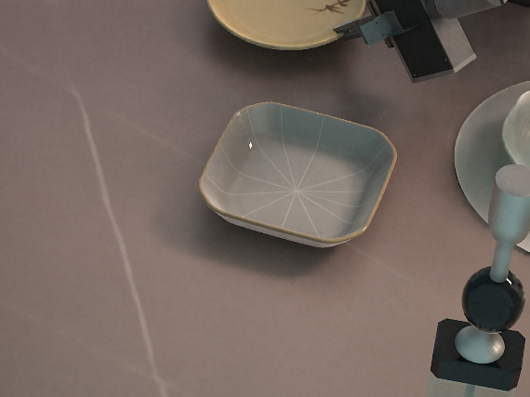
The real-world distance between the clear stand at (494, 363) and the grey rectangular dish at (304, 164) is approximately 0.58 m.
The range from the camera to the grey rectangular dish at (304, 164) is 2.08 m.
In reality, the grey rectangular dish at (304, 164) is 0.20 m wide.
The camera sees the clear stand at a depth of 1.56 m.
